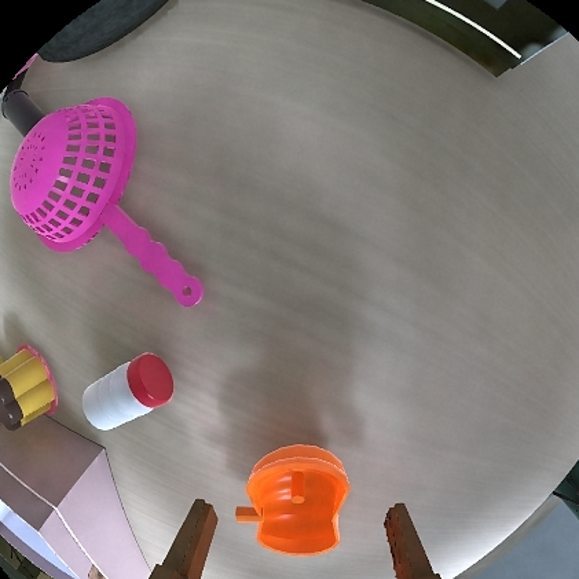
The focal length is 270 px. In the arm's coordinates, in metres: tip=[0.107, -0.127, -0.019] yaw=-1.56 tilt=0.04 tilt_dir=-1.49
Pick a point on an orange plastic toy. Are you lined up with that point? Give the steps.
Orange plastic toy: pixel (306, 505)
Going straight down, the gripper lands at: (298, 497)
Offset right in the picture ≈ 0.003 m
Offset up in the picture ≈ -0.020 m
Picture right, in the arm's axes = (cos(yaw), sin(yaw)) = (cos(-1.56), sin(-1.56)) = (0.011, -1.000)
Picture up, in the arm's axes = (-sin(yaw), cos(yaw)) = (1.000, 0.011)
Move = offset right × picture right + offset up × picture up = 0.003 × (0.011, -1.000) + (-0.020) × (1.000, 0.011) = (-0.020, -0.003) m
New position = tip + move = (0.107, -0.127) + (-0.020, -0.003) = (0.087, -0.130) m
Distance to move = √((-0.020)² + (-0.003)²) = 0.02022 m
Lined up (within 0.02 m)? 0.02022 ≥ 0.02, so no
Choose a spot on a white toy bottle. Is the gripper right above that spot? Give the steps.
White toy bottle: pixel (118, 405)
Going straight down, the gripper lands at: (298, 497)
Offset right in the picture ≈ -0.067 m
Offset up in the picture ≈ 0.047 m
Picture right, in the arm's axes = (cos(yaw), sin(yaw)) = (cos(-1.56), sin(-1.56)) = (0.011, -1.000)
Picture up, in the arm's axes = (-sin(yaw), cos(yaw)) = (1.000, 0.011)
Move = offset right × picture right + offset up × picture up = -0.067 × (0.011, -1.000) + 0.047 × (1.000, 0.011) = (0.046, 0.068) m
New position = tip + move = (0.107, -0.127) + (0.046, 0.068) = (0.153, -0.059) m
Distance to move = √(0.046² + 0.068²) = 0.082 m
Lined up (within 0.02 m)? 0.082 ≥ 0.02, so no
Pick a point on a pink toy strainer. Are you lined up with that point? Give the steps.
Pink toy strainer: pixel (121, 161)
Going straight down, the gripper lands at: (298, 497)
Offset right in the picture ≈ -0.069 m
Offset up in the picture ≈ 0.141 m
Picture right, in the arm's axes = (cos(yaw), sin(yaw)) = (cos(-1.56), sin(-1.56)) = (0.011, -1.000)
Picture up, in the arm's axes = (-sin(yaw), cos(yaw)) = (1.000, 0.011)
Move = offset right × picture right + offset up × picture up = -0.069 × (0.011, -1.000) + 0.141 × (1.000, 0.011) = (0.140, 0.071) m
New position = tip + move = (0.107, -0.127) + (0.140, 0.071) = (0.247, -0.056) m
Distance to move = √(0.140² + 0.071²) = 0.157 m
Lined up (within 0.02 m)? 0.157 ≥ 0.02, so no
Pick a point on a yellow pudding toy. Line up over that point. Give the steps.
Yellow pudding toy: pixel (29, 392)
Going straight down, the gripper lands at: (298, 497)
Offset right in the picture ≈ -0.144 m
Offset up in the picture ≈ 0.042 m
Picture right, in the arm's axes = (cos(yaw), sin(yaw)) = (cos(-1.56), sin(-1.56)) = (0.011, -1.000)
Picture up, in the arm's axes = (-sin(yaw), cos(yaw)) = (1.000, 0.011)
Move = offset right × picture right + offset up × picture up = -0.144 × (0.011, -1.000) + 0.042 × (1.000, 0.011) = (0.040, 0.144) m
New position = tip + move = (0.107, -0.127) + (0.040, 0.144) = (0.147, 0.017) m
Distance to move = √(0.040² + 0.144²) = 0.149 m
Lined up before the move (within 0.02 m)? 0.149 ≥ 0.02, so no
